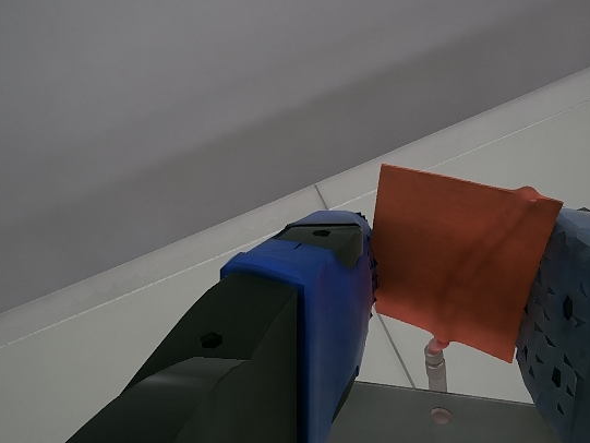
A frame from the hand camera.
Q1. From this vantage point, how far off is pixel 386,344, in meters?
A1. ~0.379 meters

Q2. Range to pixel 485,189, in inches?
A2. ~3.8 inches

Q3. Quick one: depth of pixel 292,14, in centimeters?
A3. ~55.7 centimeters

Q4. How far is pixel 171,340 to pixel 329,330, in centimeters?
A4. ~2.2 centimeters

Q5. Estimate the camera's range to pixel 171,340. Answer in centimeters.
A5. ~8.2 centimeters

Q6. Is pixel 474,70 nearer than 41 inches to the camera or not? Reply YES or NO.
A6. YES

